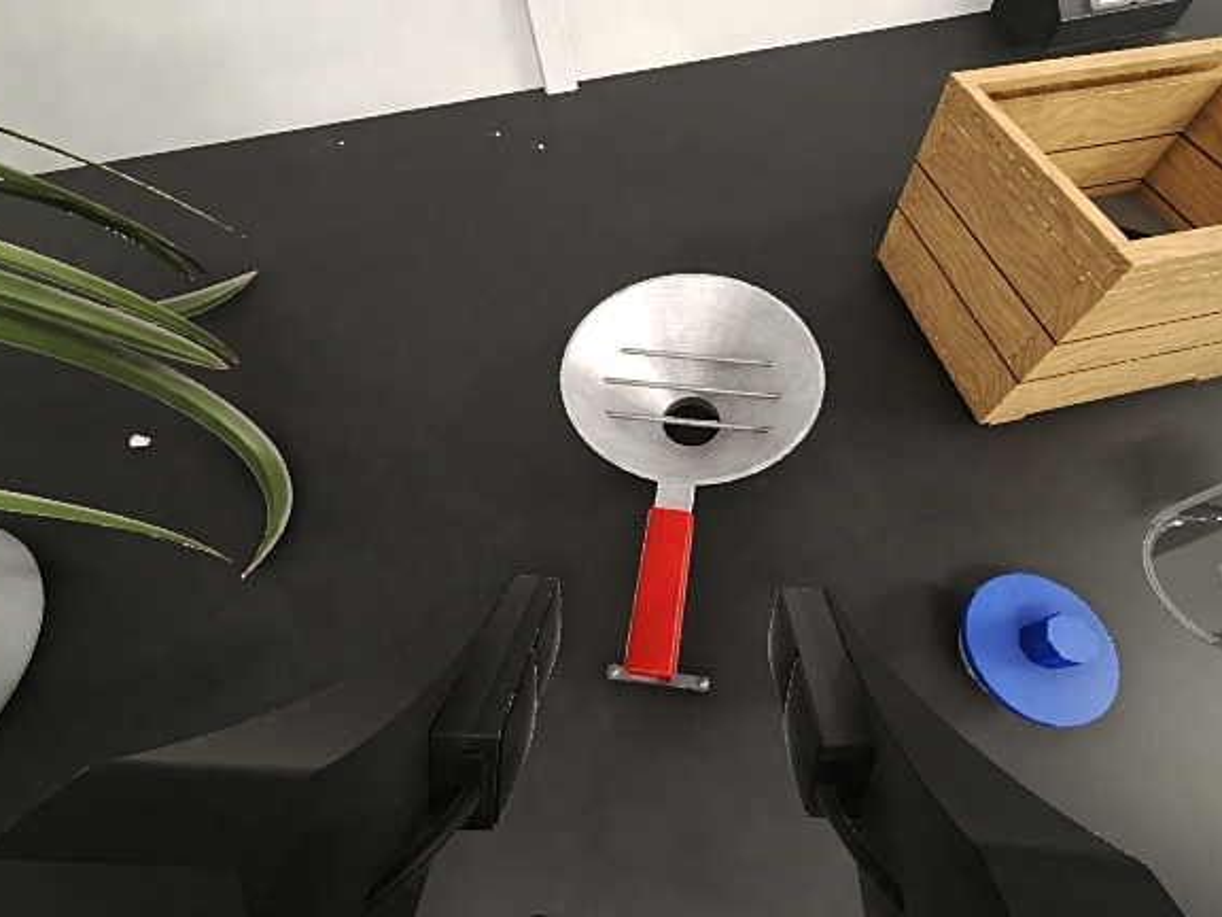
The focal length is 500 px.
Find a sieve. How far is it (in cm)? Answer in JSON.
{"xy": [766, 404], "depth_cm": 23.2}
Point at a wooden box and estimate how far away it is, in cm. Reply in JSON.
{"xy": [1182, 198], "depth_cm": 27.9}
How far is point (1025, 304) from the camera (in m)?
0.21
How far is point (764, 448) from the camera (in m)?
0.21
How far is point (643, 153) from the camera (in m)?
0.38
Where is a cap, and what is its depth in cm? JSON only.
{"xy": [1036, 676], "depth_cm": 18.1}
